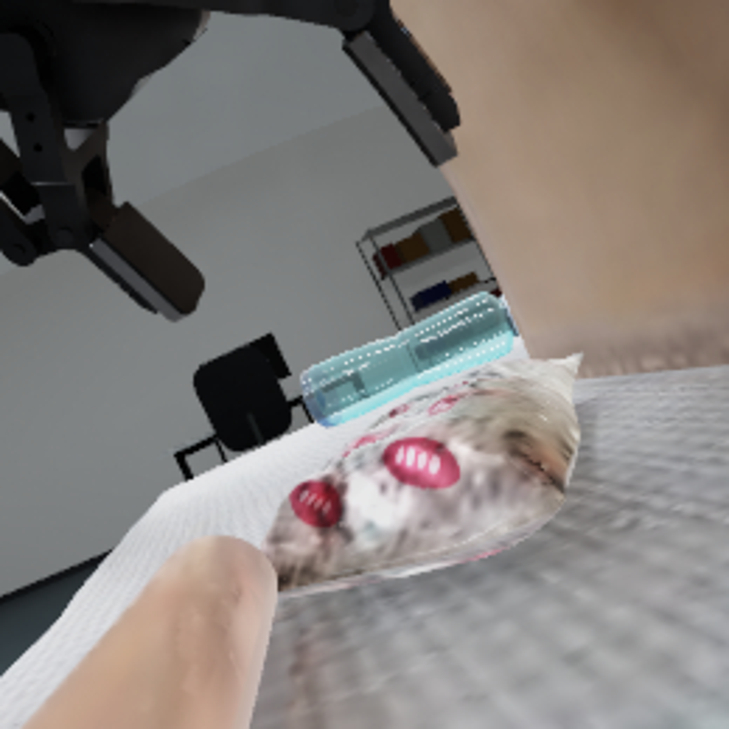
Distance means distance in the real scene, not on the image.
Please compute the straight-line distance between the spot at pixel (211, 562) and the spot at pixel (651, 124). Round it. 8 inches
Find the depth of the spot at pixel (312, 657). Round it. 5 inches
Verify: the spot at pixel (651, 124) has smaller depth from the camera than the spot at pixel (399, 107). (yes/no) No
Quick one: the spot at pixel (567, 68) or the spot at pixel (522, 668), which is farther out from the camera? The spot at pixel (567, 68)
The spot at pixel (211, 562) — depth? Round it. 5 inches
